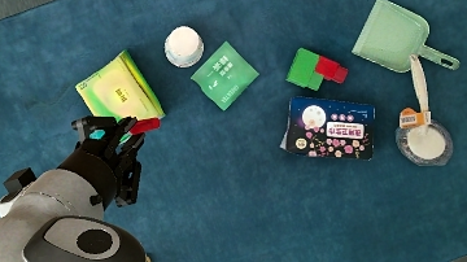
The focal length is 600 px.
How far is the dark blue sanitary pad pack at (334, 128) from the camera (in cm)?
105.5
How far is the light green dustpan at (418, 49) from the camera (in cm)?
107.8
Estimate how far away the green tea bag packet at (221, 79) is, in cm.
113.1
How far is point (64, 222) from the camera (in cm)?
56.6
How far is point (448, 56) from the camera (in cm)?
110.4
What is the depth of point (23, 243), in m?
0.56
